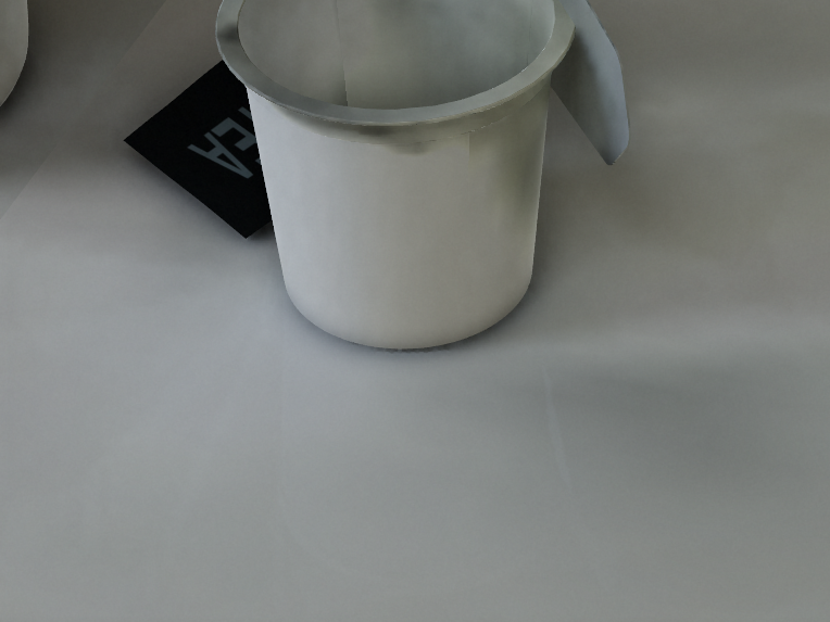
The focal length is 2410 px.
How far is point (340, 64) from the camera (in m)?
0.361
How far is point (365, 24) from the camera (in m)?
0.360
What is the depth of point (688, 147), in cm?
38.8
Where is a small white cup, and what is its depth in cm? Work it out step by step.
Pixel: (427, 98)
Edges: (263, 173), (623, 71)
Apparent size = √((623 - 263)² + (173 - 71)²) = 374 px
Actual size ≈ 5.4 cm
Depth = focal length · actual size / apparent size = 2410 · 5.4 / 374 = 34.8 cm
